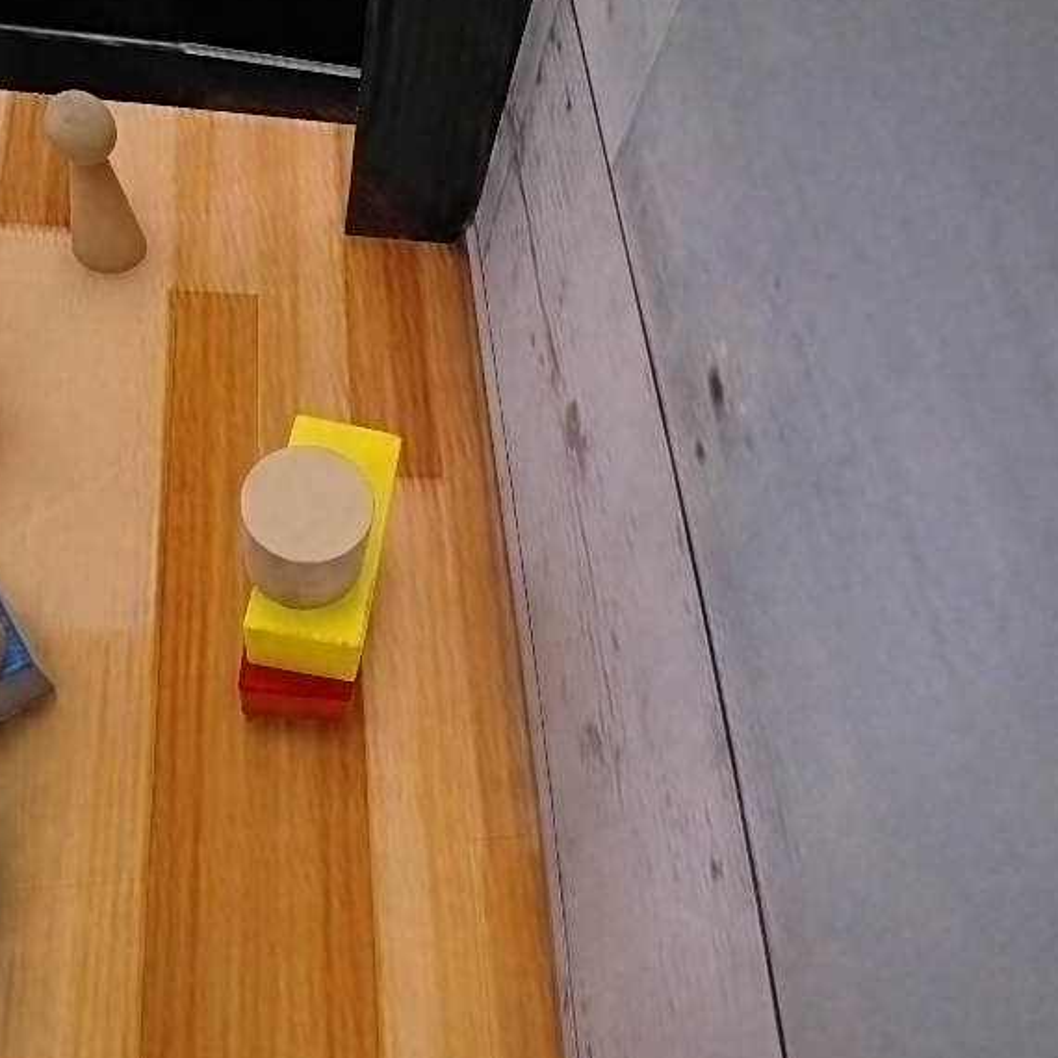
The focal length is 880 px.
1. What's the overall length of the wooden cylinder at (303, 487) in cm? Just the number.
3.9
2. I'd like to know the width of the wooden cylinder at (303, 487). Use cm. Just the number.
2.7
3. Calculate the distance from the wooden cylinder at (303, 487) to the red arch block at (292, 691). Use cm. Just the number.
6.6
